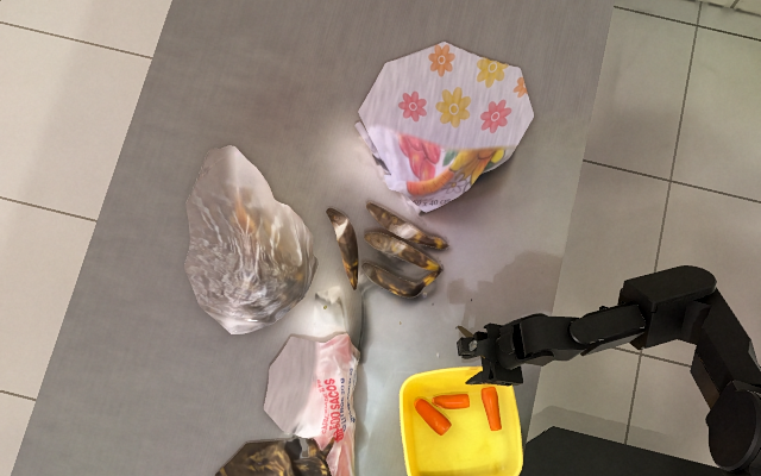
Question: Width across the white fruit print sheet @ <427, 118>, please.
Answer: The estimated width of the white fruit print sheet @ <427, 118> is 33 centimetres.

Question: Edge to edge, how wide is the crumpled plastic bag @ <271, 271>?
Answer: From the image, the width of the crumpled plastic bag @ <271, 271> is estimated at 29 centimetres.

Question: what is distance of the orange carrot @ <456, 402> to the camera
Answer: From the viewpoint of this photo, the orange carrot @ <456, 402> is 186 centimetres away.

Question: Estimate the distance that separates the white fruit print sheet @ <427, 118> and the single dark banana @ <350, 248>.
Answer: Going straight from the white fruit print sheet @ <427, 118> to the single dark banana @ <350, 248> covers 31 centimetres.

